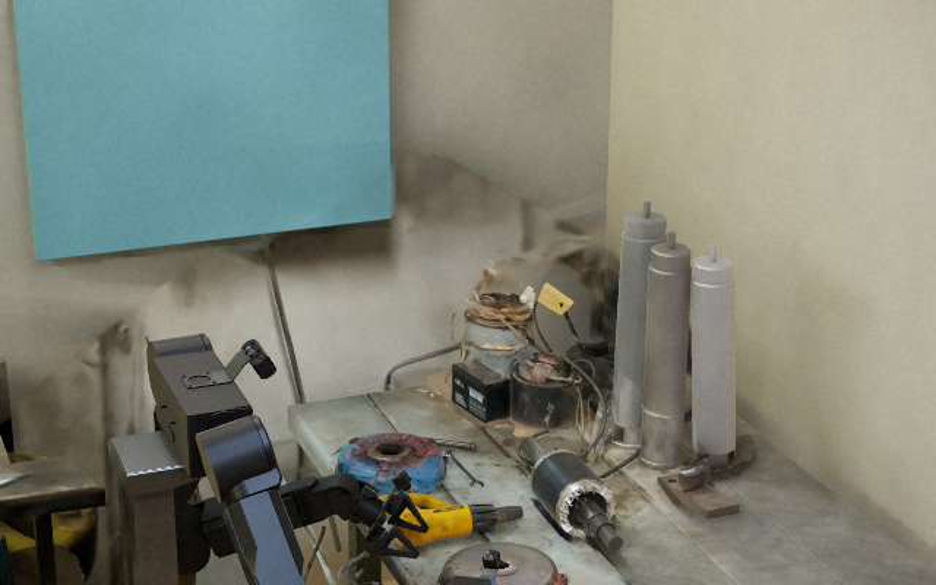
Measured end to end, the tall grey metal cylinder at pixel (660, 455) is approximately 52 cm.
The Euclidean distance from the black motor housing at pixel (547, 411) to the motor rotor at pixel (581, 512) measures 53 cm.
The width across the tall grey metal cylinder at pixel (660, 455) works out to 9 cm.
